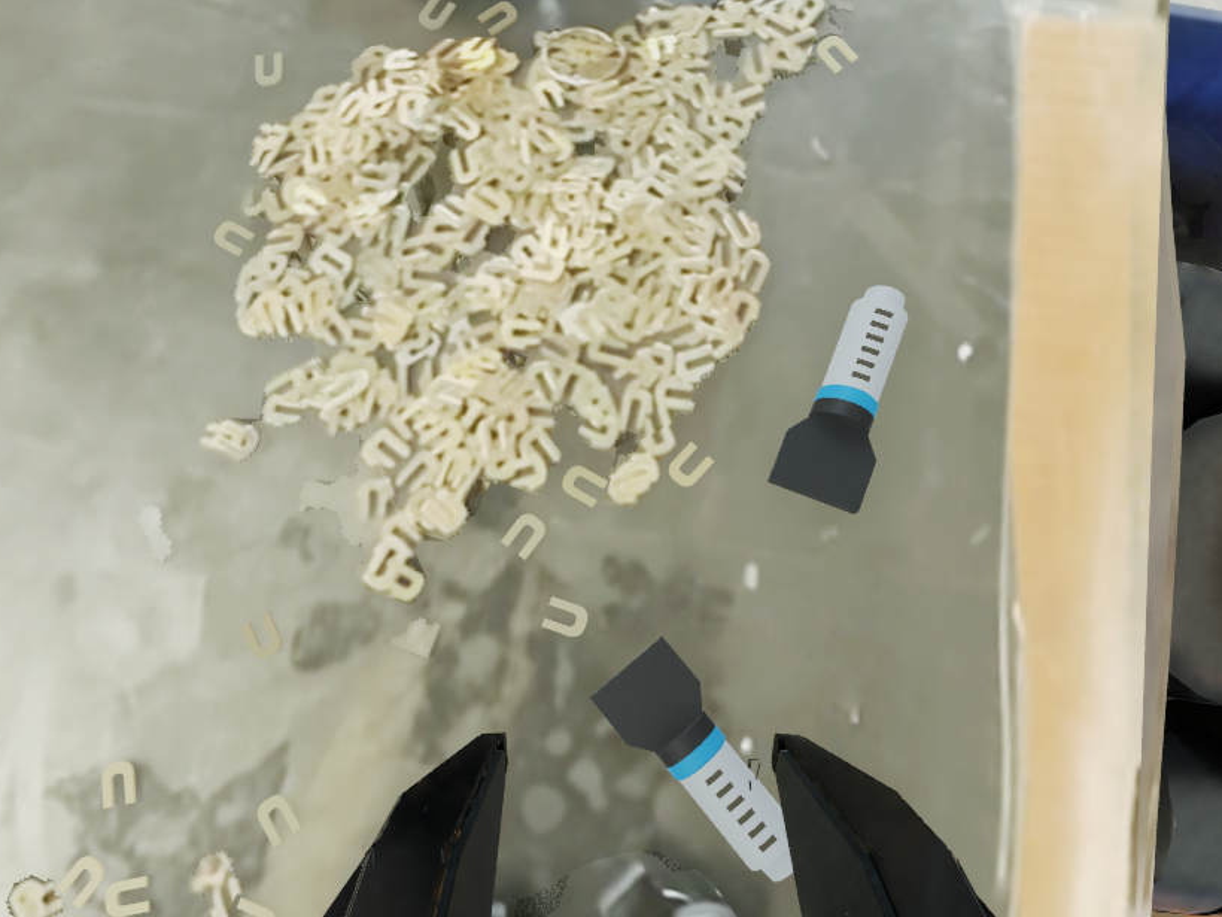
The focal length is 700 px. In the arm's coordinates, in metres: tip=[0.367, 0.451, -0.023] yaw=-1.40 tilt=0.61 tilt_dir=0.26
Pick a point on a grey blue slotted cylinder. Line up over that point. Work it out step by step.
Grey blue slotted cylinder: at (821, 461)
Spot straight below the gripper: (641, 694)
Offset right in the picture ≈ 0.046 m
Offset up in the picture ≈ 0.057 m
Picture right, in the arm's axes = (cos(yaw), sin(yaw)) = (cos(-1.40), sin(-1.40)) = (0.170, -0.985)
Picture up, in the arm's axes = (-sin(yaw), cos(yaw)) = (0.985, 0.170)
Move = offset right × picture right + offset up × picture up = 0.046 × (0.170, -0.985) + 0.057 × (0.985, 0.170) = (0.064, -0.036) m
New position = tip + move = (0.367, 0.451) + (0.064, -0.036) = (0.431, 0.415) m
Distance to move = √(0.064² + (-0.036)²) = 0.073 m
Lined up already (within 0.02 m)? 0.073 ≥ 0.02, so no
